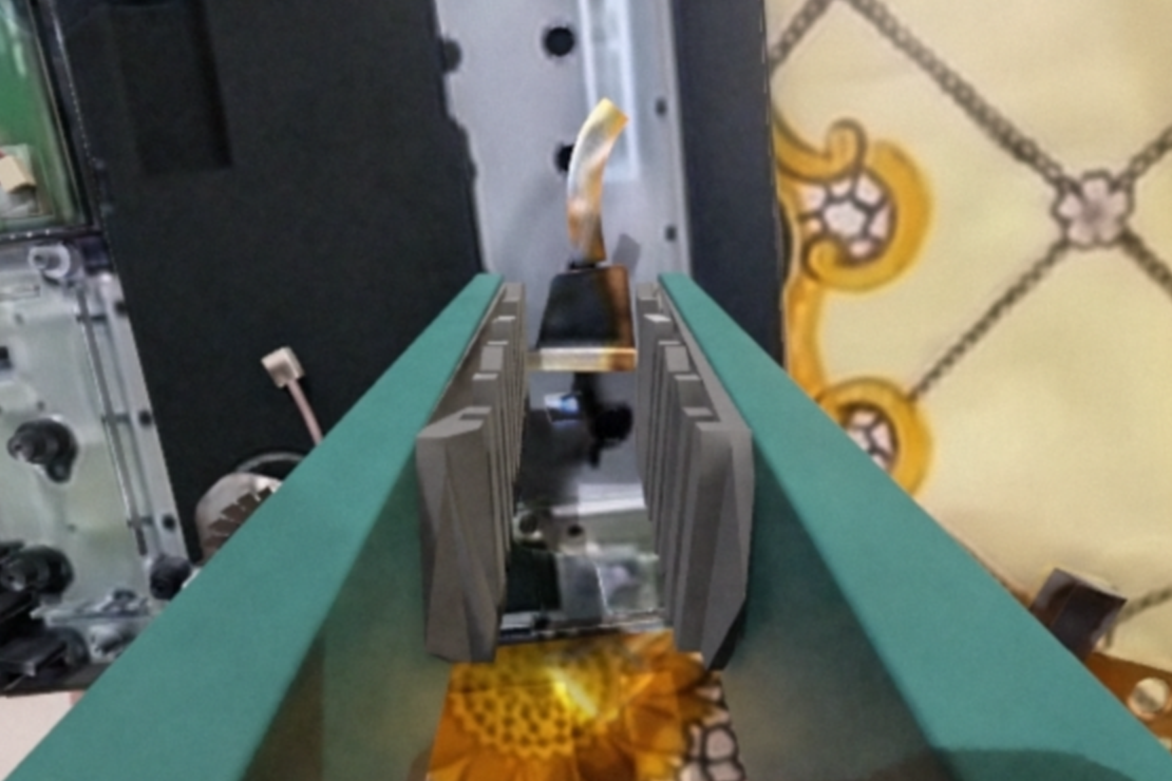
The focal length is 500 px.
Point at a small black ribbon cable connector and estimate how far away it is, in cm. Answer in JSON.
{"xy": [583, 319], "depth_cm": 7.7}
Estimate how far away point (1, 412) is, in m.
0.102
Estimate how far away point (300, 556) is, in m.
0.025
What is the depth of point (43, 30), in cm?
9.2
